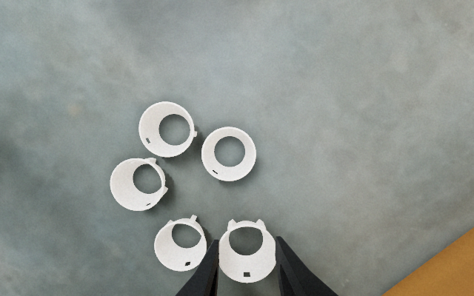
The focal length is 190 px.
width of the white plastic ring located at 237,263	0.036 m
